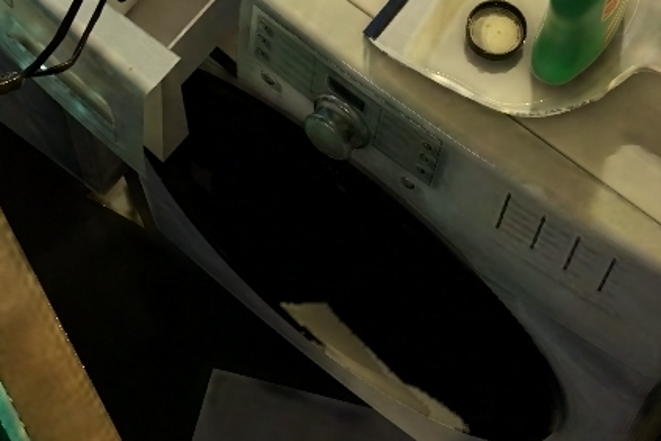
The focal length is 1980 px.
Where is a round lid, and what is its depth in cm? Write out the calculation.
Position in the image: (502, 24)
Edges: (465, 30), (526, 30)
Apparent size = 526 - 465 = 61 px
Actual size ≈ 5.0 cm
Distance = focal length × actual size / apparent size = 1980 × 5.0 / 61 = 162.3 cm
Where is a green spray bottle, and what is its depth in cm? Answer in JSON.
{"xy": [583, 17], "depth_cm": 151.6}
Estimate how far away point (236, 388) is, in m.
2.58
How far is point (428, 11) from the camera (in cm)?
162.2
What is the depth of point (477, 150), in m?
1.59
